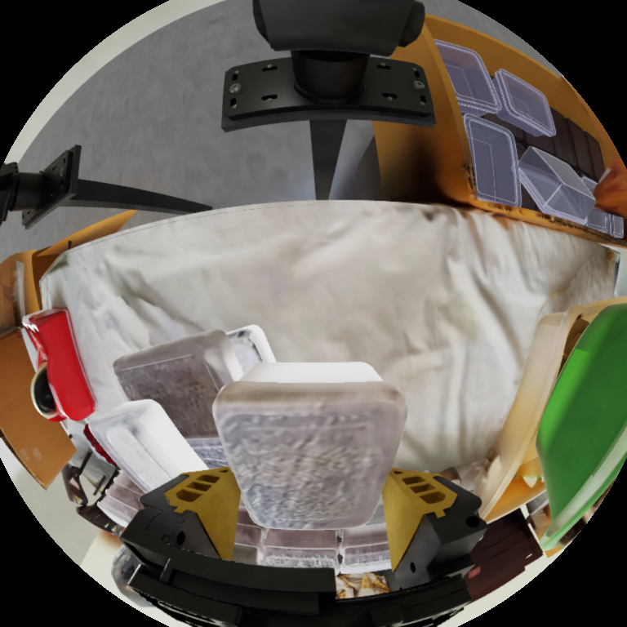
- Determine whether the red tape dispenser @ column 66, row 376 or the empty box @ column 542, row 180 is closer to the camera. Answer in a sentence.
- Out of the red tape dispenser @ column 66, row 376 and the empty box @ column 542, row 180, closest to the camera is the empty box.
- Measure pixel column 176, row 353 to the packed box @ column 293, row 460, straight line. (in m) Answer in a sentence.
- In the real scene, pixel column 176, row 353 and the packed box @ column 293, row 460 are separated by 0.110 meters, point to point.
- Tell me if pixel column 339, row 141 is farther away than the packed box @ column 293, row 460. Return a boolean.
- true
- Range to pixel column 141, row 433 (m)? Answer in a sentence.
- The distance from the camera to pixel column 141, row 433 is 0.126 meters.
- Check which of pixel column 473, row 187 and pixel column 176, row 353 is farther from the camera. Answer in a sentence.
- Between pixel column 473, row 187 and pixel column 176, row 353, the greater distance from the camera belongs to pixel column 473, row 187.
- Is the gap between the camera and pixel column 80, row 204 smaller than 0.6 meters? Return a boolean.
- true
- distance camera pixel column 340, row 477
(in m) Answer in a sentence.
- Pixel column 340, row 477 appears at a camera distance of 0.108 meters.
